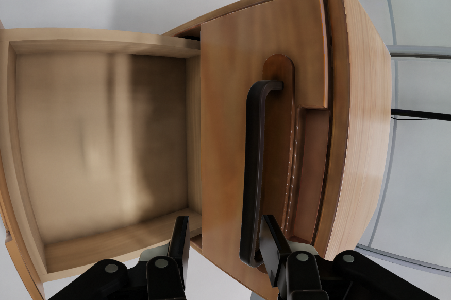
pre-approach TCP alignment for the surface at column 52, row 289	Left 31 cm / down 27 cm
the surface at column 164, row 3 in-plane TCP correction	Left 9 cm / up 26 cm
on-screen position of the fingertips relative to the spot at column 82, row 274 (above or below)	Above
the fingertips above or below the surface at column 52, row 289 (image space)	Above
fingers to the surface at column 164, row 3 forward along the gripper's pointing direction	31 cm
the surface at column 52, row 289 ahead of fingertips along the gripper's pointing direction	13 cm
